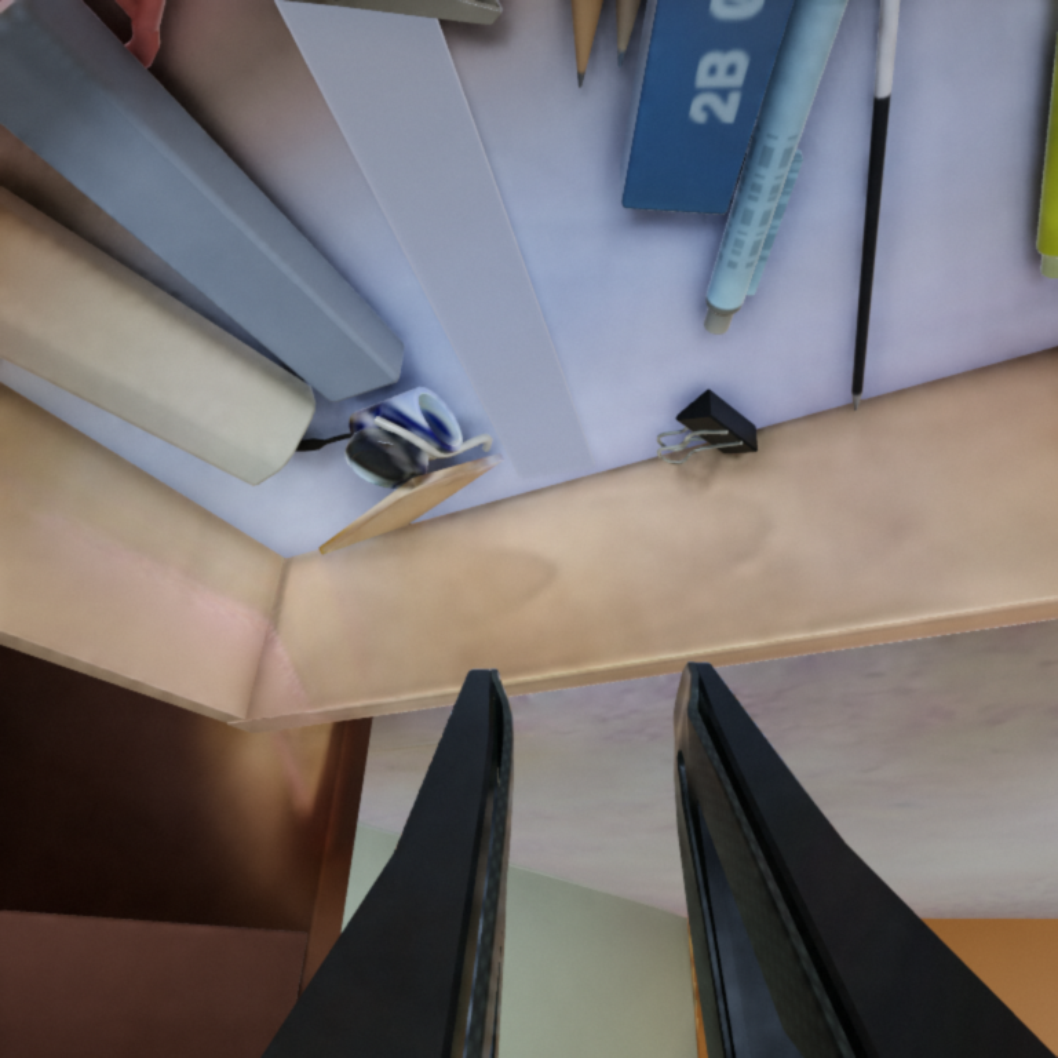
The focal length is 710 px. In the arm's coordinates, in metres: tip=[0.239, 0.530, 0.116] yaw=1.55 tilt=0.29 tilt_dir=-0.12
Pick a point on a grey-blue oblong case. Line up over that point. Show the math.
Grey-blue oblong case: at (153, 150)
Spot straight below the gripper: (584, 209)
Offset right in the image ≈ -0.087 m
Offset up in the image ≈ 0.023 m
Image right, in the arm's axes = (cos(yaw), sin(yaw)) = (cos(1.55), sin(1.55)) = (0.021, 1.000)
Image up, in the arm's axes = (-sin(yaw), cos(yaw)) = (-1.000, 0.021)
Move = offset right * image right + offset up * image up = -0.087 * (0.021, 1.000) + 0.023 * (-1.000, 0.021) = (-0.025, -0.087) m
Goal = tip + move = (0.239, 0.530) + (-0.025, -0.087) = (0.214, 0.443) m
Distance to move = sqrt((-0.025)^2 + (-0.087)^2) = 0.091 m
Lined up before moving (within 0.02 m)? 0.091 >= 0.02, so no
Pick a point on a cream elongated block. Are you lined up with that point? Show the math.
Cream elongated block: at (248, 420)
Spot straight below the gripper: (584, 209)
Offset right in the image ≈ -0.089 m
Offset up in the image ≈ -0.046 m
Image right, in the arm's axes = (cos(yaw), sin(yaw)) = (cos(1.55), sin(1.55)) = (0.021, 1.000)
Image up, in the arm's axes = (-sin(yaw), cos(yaw)) = (-1.000, 0.021)
Move = offset right * image right + offset up * image up = -0.089 * (0.021, 1.000) + (-0.046) * (-1.000, 0.021) = (0.044, -0.090) m
Goal = tip + move = (0.239, 0.530) + (0.044, -0.090) = (0.283, 0.440) m
Distance to move = sqrt(0.044^2 + (-0.090)^2) = 0.100 m
Lined up (within 0.02 m)? 0.100 >= 0.02, so no
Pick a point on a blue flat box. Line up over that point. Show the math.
Blue flat box: at (674, 154)
Spot straight below the gripper: (584, 209)
Offset right in the image ≈ 0.017 m
Offset up in the image ≈ 0.021 m
Image right, in the arm's axes = (cos(yaw), sin(yaw)) = (cos(1.55), sin(1.55)) = (0.021, 1.000)
Image up, in the arm's axes = (-sin(yaw), cos(yaw)) = (-1.000, 0.021)
Move = offset right * image right + offset up * image up = 0.017 * (0.021, 1.000) + 0.021 * (-1.000, 0.021) = (-0.021, 0.017) m
Goal = tip + move = (0.239, 0.530) + (-0.021, 0.017) = (0.218, 0.547) m
Distance to move = sqrt((-0.021)^2 + 0.017^2) = 0.027 m
Lined up before moving (within 0.02 m)? 0.027 >= 0.02, so no
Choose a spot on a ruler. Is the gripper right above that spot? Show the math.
Ruler: at (378, 79)
Spot straight below the gripper: (584, 209)
Offset right in the image ≈ -0.044 m
Offset up in the image ≈ 0.029 m
Image right, in the arm's axes = (cos(yaw), sin(yaw)) = (cos(1.55), sin(1.55)) = (0.021, 1.000)
Image up, in the arm's axes = (-sin(yaw), cos(yaw)) = (-1.000, 0.021)
Move = offset right * image right + offset up * image up = -0.044 * (0.021, 1.000) + 0.029 * (-1.000, 0.021) = (-0.030, -0.043) m
Goal = tip + move = (0.239, 0.530) + (-0.030, -0.043) = (0.209, 0.487) m
Distance to move = sqrt((-0.030)^2 + (-0.043)^2) = 0.052 m
Lined up (within 0.02 m)? 0.052 >= 0.02, so no
